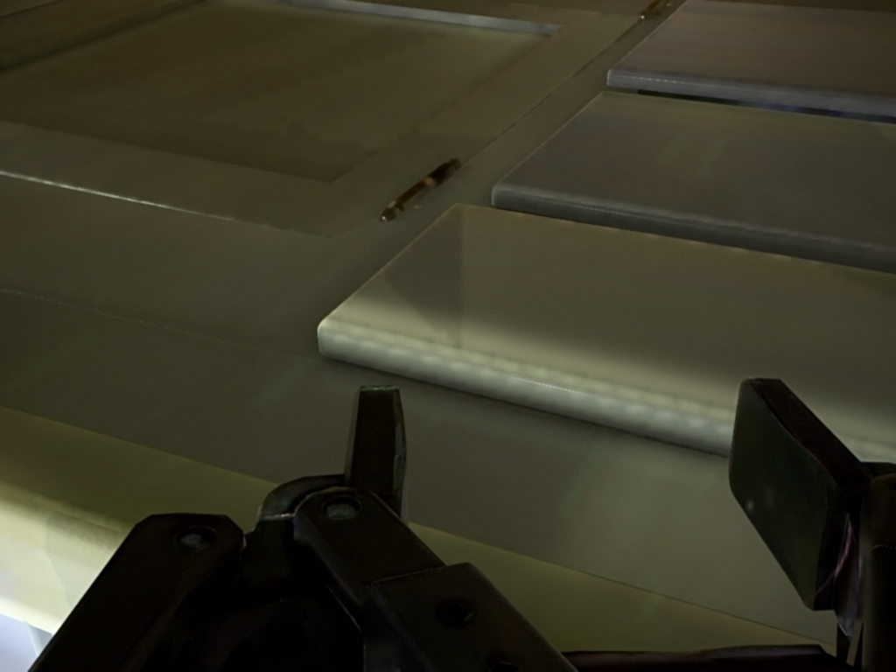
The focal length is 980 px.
### Tell me how much farther the gripper must advance to line up with pixel <885, 199>.
A) 42.7 centimeters B) 22.6 centimeters C) 12.0 centimeters
B

### How far forward, along the gripper's axis, is pixel <629, 168> from the tips of the jaws?
A) 43.6 centimeters B) 26.9 centimeters
B

### For alignment with pixel <843, 79>, how much vertical motion in the tool frame does the gripper need? I need it in cm.
1.8 centimeters up

### Can you confirm pixel <629, 168> lies to the right of the end effector?
A) No B) Yes
B

### Please report the left/right offset of pixel <885, 199> from the gripper.
A) 17.0 centimeters left B) 17.0 centimeters right
B

### How far ahead, along the approach direction, is pixel <843, 79> from the gripper fingers?
A) 60.2 centimeters B) 36.2 centimeters
B

### Does pixel <843, 79> appear on the right-hand side relative to the gripper?
A) Yes B) No
A

